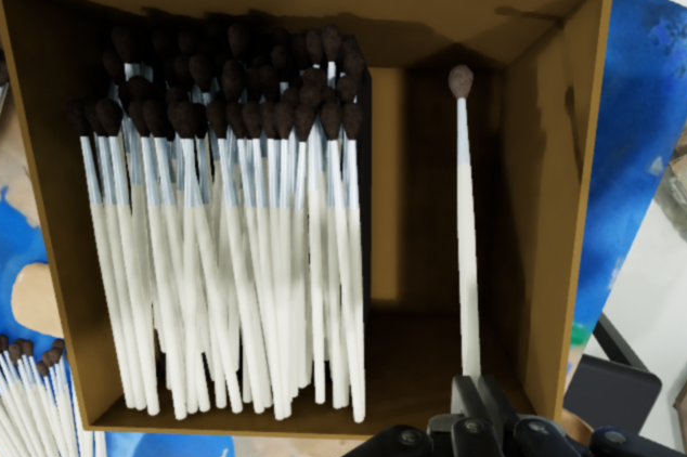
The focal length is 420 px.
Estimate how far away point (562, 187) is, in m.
0.245
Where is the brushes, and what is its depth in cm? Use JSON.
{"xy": [274, 112], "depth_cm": 22.8}
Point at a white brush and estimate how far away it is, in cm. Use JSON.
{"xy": [464, 209], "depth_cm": 18.5}
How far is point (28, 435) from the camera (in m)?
0.512
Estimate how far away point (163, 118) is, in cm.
23.4
